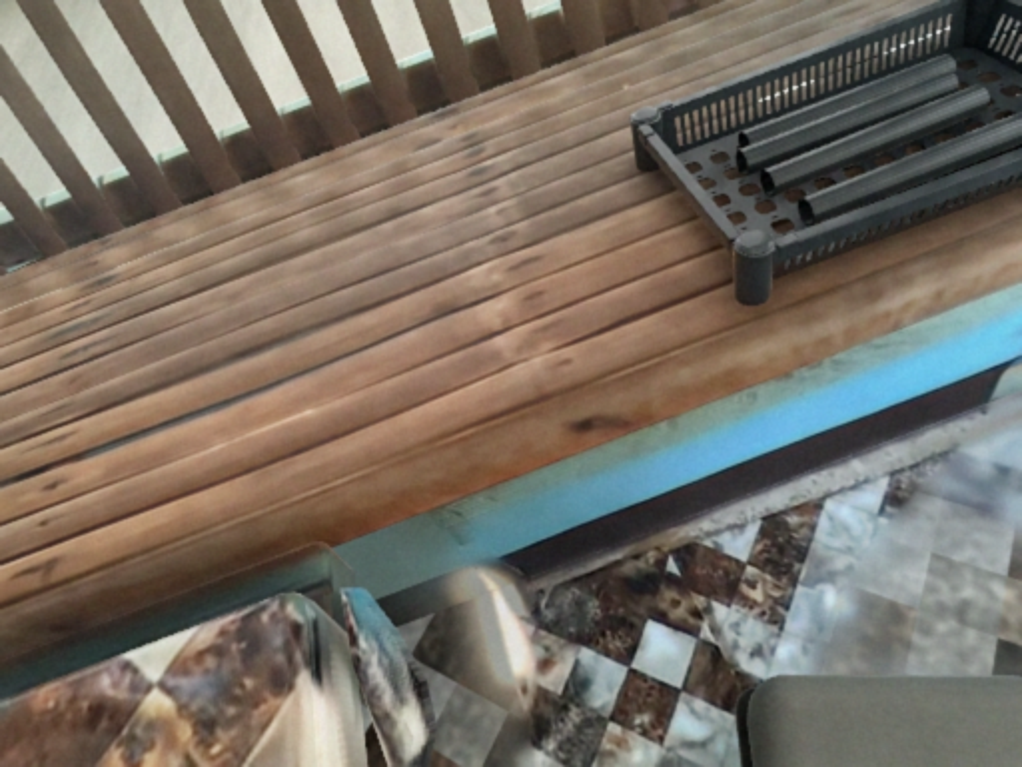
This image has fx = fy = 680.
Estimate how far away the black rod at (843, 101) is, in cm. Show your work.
Physical span ≈ 14.3 cm
Opposite edges: (738, 138), (955, 62)
Span in the image = √((955 − 738)² + (138 − 62)²) = 230 px
Depth = focal length × physical span / span in the image = 680 × 14.3 / 230 = 42.3 cm
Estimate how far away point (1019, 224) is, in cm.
37.8
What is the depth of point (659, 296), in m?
0.404
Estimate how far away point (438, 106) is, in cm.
61.6
